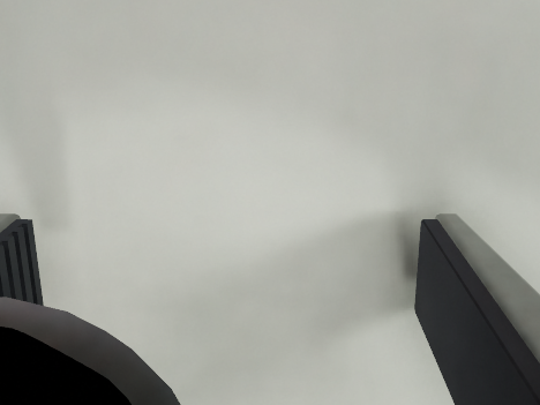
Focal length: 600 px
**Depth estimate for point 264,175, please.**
5.2 inches

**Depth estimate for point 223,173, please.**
5.3 inches

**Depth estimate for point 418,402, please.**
5.2 inches

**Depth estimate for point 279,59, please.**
5.1 inches

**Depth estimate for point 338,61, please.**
5.0 inches

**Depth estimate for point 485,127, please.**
4.8 inches

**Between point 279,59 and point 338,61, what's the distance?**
0.5 inches

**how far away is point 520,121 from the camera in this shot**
4.8 inches

